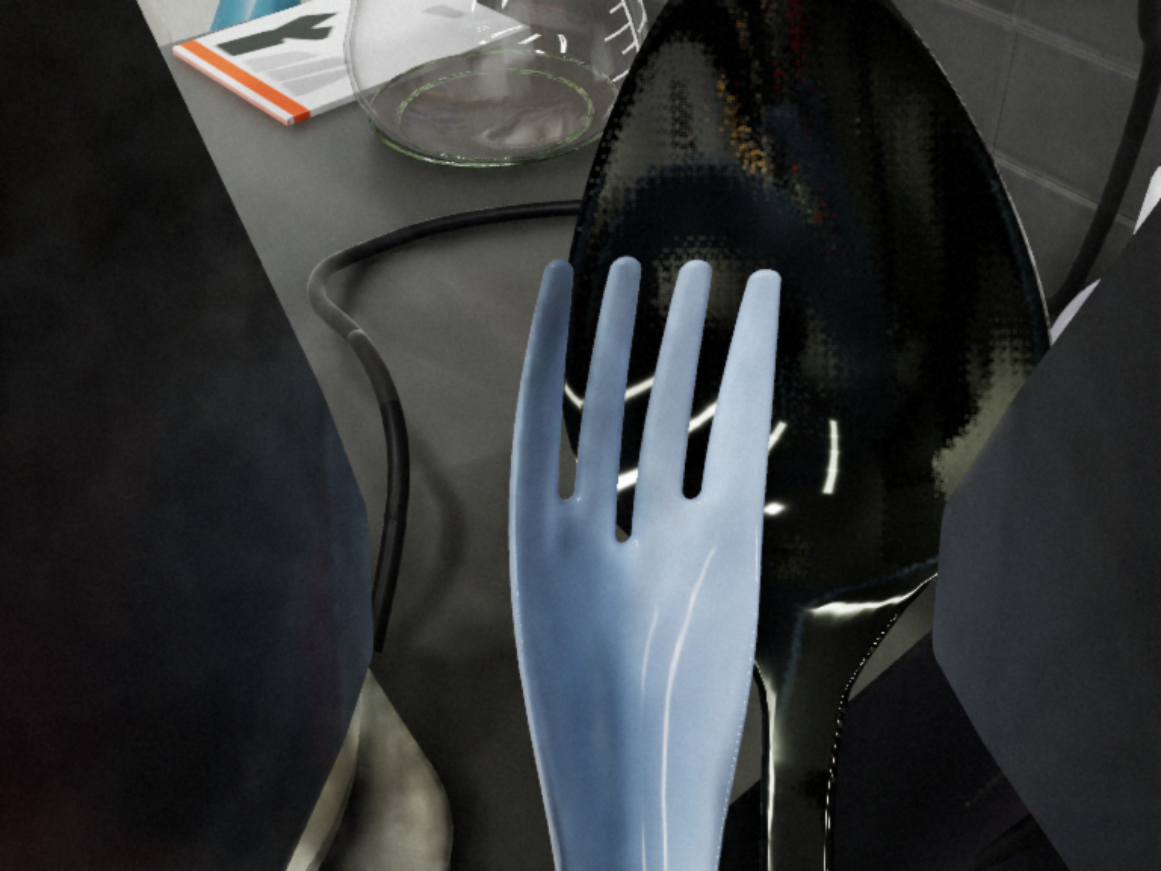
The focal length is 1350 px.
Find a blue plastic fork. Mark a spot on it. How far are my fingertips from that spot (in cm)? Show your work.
Where the fingertips would meet: pixel (654, 573), depth ≈ 10.0 cm
Blue plastic fork: pixel (609, 628), depth ≈ 14.5 cm
Forward = object depth - fingertip depth = 14.5 - 10.0 = 4.5 cm
Right of the fingertips ≈ -0.2 cm
Down from the fingertips ≈ 1.0 cm
Distance = √(forward² + right² + down²) = √(4.5² + (-0.2)² + 1.0²) = 4.6 cm
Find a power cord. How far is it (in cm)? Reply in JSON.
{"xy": [362, 353], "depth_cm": 39.6}
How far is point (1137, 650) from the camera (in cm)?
6.7
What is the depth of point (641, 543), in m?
0.146
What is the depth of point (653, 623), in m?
0.147
